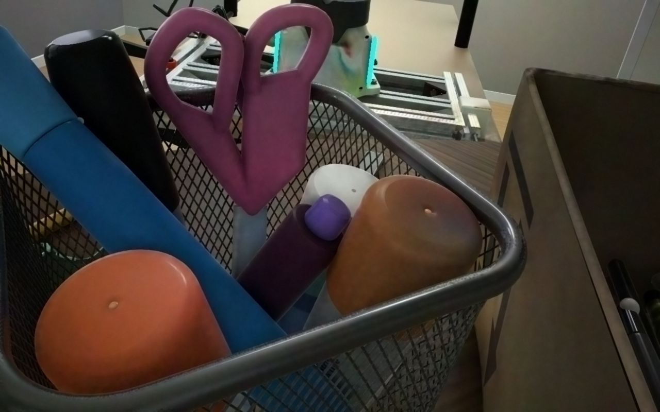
Q1. So is the point at (416, 162) further from the camera than 70 mm, would you say?
A1. yes

Q2. Determine the distance from the pen holder at (176, 390) to the pink scissors at (263, 116). Give it in millimetres. Number only.
A2. 91

Q3. In this photo, does the point at (431, 311) lie less than 220 mm from the point the shot was taken from?
A3. yes

